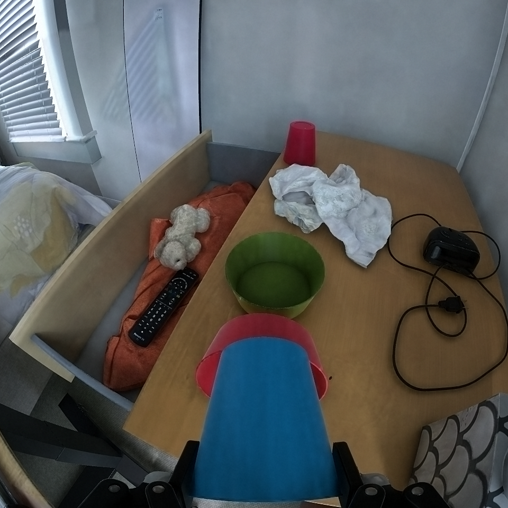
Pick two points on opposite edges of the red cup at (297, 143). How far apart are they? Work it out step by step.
True span ~ 6.4 cm
Edges: (285, 143), (315, 143)
Span in the image = 315 - 285 = 30 px
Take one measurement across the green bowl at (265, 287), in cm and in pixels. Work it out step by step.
True span ~ 12.1 cm
Edges: (224, 267), (323, 280)
Span in the image = sqrt((323 - 224)**2 + (280 - 267)**2) = 100 px
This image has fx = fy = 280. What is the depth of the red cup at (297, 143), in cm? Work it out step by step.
Depth = focal length * true span / span in the image = 280 * 6.4 / 30 = 59.7 cm
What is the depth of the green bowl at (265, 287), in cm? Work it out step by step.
Depth = focal length * true span / span in the image = 280 * 12.1 / 100 = 33.9 cm
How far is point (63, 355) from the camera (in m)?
0.444
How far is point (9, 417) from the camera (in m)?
0.312
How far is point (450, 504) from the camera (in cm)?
12.0
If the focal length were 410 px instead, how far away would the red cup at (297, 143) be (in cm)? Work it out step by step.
Depth = focal length * true span / span in the image = 410 * 6.4 / 30 = 87.5 cm
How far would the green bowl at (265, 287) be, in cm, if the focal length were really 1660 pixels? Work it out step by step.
Depth = focal length * true span / span in the image = 1660 * 12.1 / 100 = 200.9 cm
